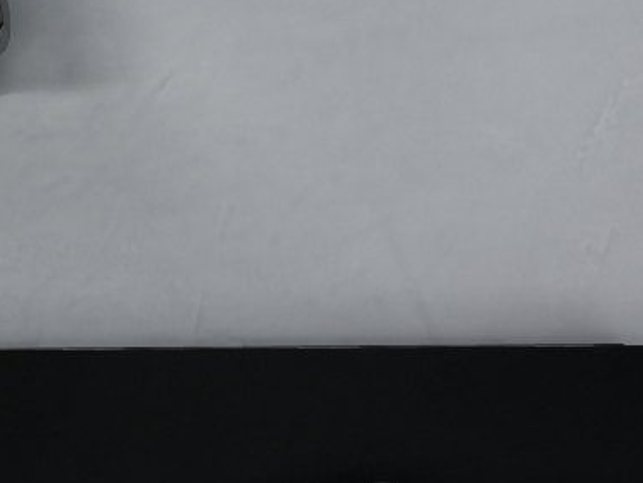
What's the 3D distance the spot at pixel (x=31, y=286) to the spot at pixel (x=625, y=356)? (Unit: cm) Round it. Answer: The estimated distance from the spot at pixel (x=625, y=356) to the spot at pixel (x=31, y=286) is 20 cm.
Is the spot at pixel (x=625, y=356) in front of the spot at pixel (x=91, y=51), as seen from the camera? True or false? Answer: true
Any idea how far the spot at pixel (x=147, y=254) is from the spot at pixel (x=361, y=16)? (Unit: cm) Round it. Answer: The spot at pixel (x=361, y=16) lies at a distance from the spot at pixel (x=147, y=254) of about 11 cm.
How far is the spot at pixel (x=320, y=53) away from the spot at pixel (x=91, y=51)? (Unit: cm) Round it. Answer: In the real scene, the spot at pixel (x=320, y=53) and the spot at pixel (x=91, y=51) are separated by 8 cm, point to point.
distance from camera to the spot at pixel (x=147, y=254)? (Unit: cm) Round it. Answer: The distance from the camera to the spot at pixel (x=147, y=254) comes out to 25 cm.
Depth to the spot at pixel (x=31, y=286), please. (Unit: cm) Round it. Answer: The camera sees the spot at pixel (x=31, y=286) at a depth of 26 cm.
